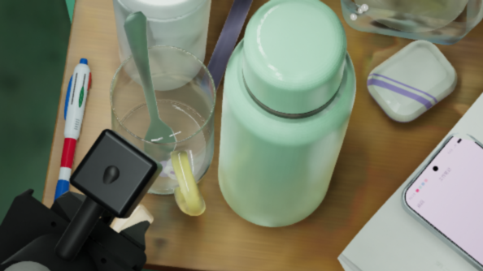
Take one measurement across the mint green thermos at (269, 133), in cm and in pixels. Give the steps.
Real size: about 8.0 cm
Edges: (221, 128), (342, 142)
Apparent size = sqrt((342 - 221)^2 + (142 - 128)^2) = 122 px
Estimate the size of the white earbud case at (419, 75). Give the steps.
Real size: about 6.1 cm
Edges: (378, 105), (445, 57)
Apparent size = sqrt((445 - 378)^2 + (105 - 57)^2) = 82 px
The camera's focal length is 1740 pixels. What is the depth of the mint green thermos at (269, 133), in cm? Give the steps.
Distance from the camera = focal length * real size / apparent size = 1740 * 8.0 / 122 = 114.1 cm
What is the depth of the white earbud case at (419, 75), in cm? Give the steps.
Distance from the camera = focal length * real size / apparent size = 1740 * 6.1 / 82 = 129.4 cm
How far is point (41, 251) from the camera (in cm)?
108.3
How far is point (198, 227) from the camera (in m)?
1.246
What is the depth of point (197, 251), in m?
1.241
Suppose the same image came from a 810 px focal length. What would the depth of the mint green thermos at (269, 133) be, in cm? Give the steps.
Distance from the camera = focal length * real size / apparent size = 810 * 8.0 / 122 = 53.1 cm
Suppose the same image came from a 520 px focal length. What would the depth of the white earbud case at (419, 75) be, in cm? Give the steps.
Distance from the camera = focal length * real size / apparent size = 520 * 6.1 / 82 = 38.7 cm
